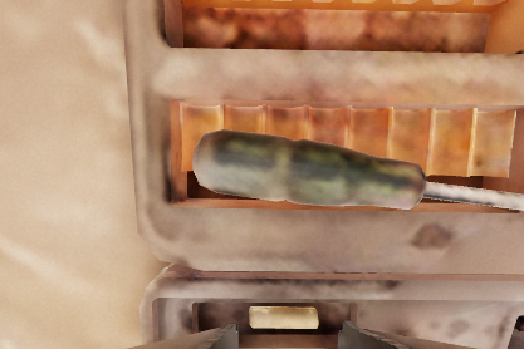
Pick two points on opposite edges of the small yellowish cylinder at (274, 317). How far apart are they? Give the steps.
Physical size ≈ 2.7 cm
Edges: (249, 317), (317, 317)
Size in the image = 317 − 249 = 68 px
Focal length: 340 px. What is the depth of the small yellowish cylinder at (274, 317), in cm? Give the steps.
Distance from the camera = focal length × physical size ÷ size in the image = 340 × 2.7 ÷ 68 = 13.5 cm
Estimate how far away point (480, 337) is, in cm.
13.4
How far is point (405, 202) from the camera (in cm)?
10.2
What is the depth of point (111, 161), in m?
0.136
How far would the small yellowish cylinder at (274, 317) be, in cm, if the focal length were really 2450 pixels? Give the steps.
Distance from the camera = focal length × physical size ÷ size in the image = 2450 × 2.7 ÷ 68 = 97.3 cm
